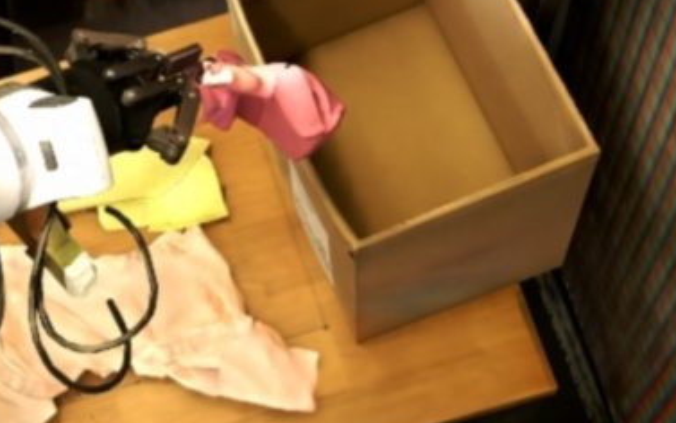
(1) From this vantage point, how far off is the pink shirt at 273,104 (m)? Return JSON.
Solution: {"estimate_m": 1.09}
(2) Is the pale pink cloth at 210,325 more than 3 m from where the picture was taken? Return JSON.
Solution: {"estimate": false}
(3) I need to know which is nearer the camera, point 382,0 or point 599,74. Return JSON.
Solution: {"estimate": "point 382,0"}
